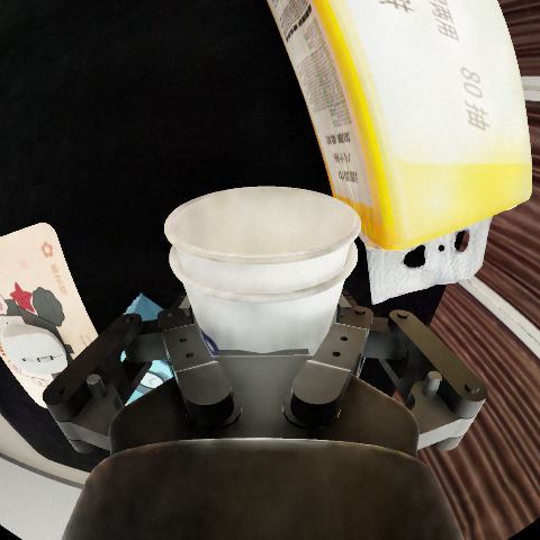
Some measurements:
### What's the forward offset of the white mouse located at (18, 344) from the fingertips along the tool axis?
2.5 centimetres

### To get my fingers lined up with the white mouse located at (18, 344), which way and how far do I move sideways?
Left: 26.8 centimetres

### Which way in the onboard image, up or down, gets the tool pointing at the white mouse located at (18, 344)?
Down

